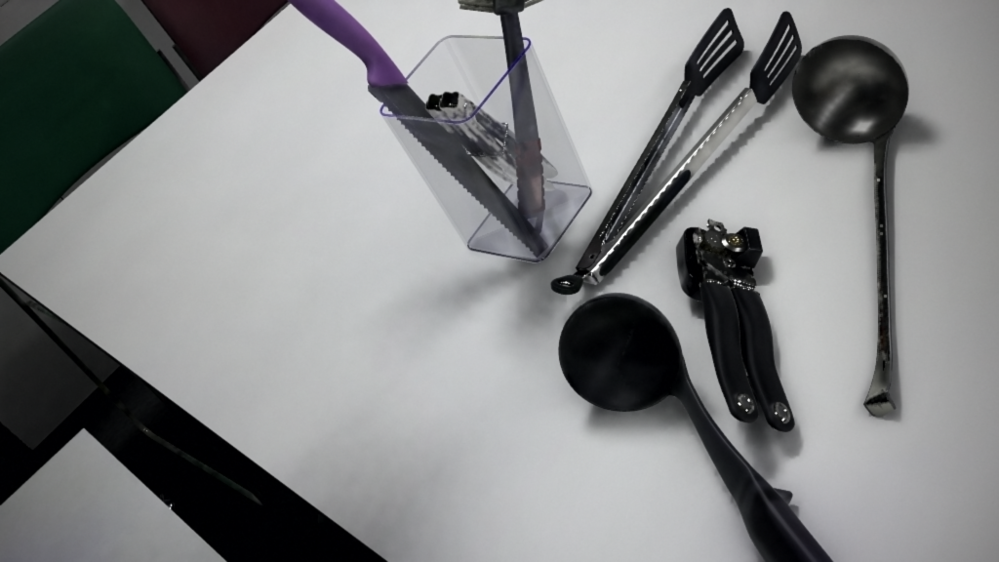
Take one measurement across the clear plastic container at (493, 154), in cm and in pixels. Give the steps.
Actual size ≈ 20.0 cm
Edge pixels: (434, 44), (560, 239)
Size in pixels = √((560 − 434)² + (239 − 44)²) = 232 px
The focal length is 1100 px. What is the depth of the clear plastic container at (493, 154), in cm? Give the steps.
Depth = focal length × actual size / size in pixels = 1100 × 20.0 / 232 = 94.8 cm
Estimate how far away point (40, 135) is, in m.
1.919
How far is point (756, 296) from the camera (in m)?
0.806
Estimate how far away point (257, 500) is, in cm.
196.5
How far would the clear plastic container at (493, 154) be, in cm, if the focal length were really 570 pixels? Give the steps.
Depth = focal length × actual size / size in pixels = 570 × 20.0 / 232 = 49.1 cm
